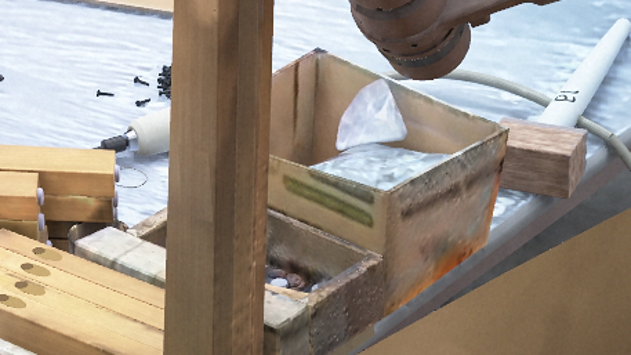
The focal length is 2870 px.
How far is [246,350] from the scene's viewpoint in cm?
241.7

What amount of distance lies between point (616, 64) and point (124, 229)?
2.180ft

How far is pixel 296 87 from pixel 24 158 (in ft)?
0.960

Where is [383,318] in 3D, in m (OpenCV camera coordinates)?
(0.063, 0.130, 2.653)

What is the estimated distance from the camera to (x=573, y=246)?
1.795 m

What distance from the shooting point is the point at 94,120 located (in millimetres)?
3007

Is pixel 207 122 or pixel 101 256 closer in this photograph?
pixel 207 122

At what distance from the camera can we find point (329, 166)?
2760 mm

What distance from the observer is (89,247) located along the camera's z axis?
102.70 inches

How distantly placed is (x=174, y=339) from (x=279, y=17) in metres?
0.884

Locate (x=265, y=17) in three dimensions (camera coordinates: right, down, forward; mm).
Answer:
(-40, -129, 2307)

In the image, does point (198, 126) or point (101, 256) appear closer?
point (198, 126)

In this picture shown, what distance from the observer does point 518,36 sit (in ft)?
10.388

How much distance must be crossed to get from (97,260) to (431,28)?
2.212 ft

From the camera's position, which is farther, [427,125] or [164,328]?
[427,125]

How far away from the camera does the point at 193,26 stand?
2.220 metres

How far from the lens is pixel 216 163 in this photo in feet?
7.452

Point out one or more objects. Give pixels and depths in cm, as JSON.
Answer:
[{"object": "wooden leg", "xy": [97, 296], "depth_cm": 254.3}, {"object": "wooden mallet", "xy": [543, 165], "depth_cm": 283.1}]
